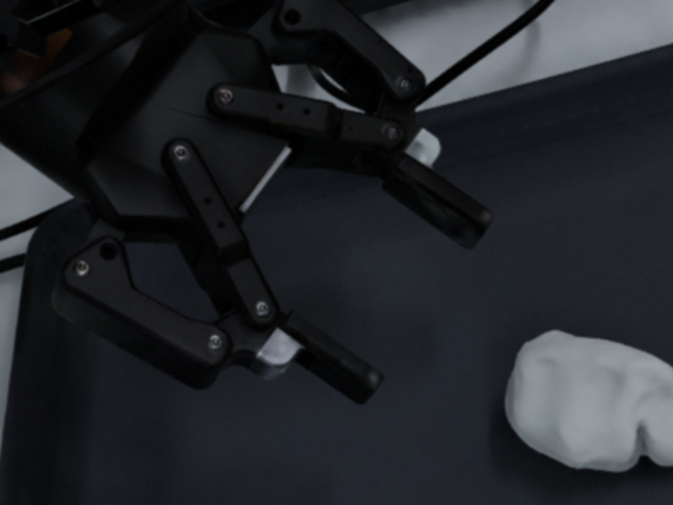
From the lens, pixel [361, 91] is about 71.1 centimeters away.
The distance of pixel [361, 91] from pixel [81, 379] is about 16.6 centimeters.
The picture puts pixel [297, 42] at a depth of 69.4 centimeters.
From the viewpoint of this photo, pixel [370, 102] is 71.0 centimeters away.
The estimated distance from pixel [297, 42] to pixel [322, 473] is 15.0 centimeters.
